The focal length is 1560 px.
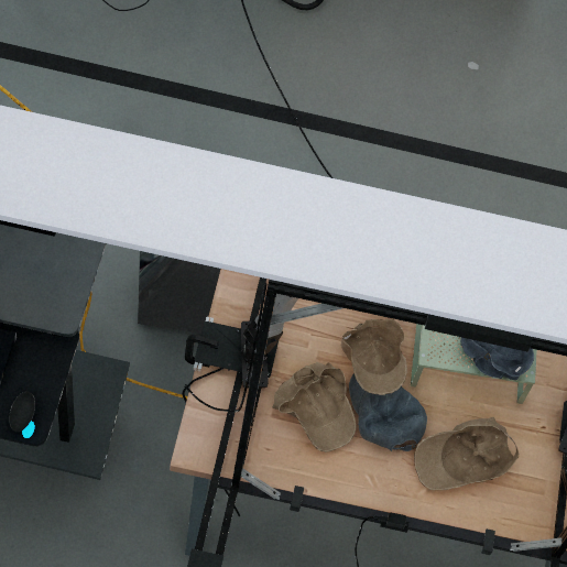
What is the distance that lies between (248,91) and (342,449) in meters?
1.977

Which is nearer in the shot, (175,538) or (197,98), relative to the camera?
(175,538)

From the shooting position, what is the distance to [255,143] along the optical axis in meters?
5.686

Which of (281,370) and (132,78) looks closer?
(281,370)

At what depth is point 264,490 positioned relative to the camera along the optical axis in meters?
4.101

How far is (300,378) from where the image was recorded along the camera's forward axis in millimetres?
4271

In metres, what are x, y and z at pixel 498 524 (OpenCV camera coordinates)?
(0.574, 0.645, 4.160)

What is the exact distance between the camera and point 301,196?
9.086 ft

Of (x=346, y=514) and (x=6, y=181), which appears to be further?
(x=346, y=514)

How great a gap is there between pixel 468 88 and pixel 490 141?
0.811 feet

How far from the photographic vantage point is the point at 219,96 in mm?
5771

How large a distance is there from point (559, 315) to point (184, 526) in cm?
250.5

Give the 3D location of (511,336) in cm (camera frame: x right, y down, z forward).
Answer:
(46.8, 10.9, 318.7)

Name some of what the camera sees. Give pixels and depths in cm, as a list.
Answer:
- mouse (28, 406): 407.0 cm
- green perforated shelf (473, 370): 420.3 cm
- blue cap (375, 415): 420.7 cm
- tan cap (490, 458): 421.5 cm

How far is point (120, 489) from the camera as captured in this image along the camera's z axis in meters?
5.008

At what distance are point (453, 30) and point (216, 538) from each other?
2264 millimetres

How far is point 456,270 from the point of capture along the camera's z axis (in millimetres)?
2727

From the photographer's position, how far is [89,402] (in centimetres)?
492.4
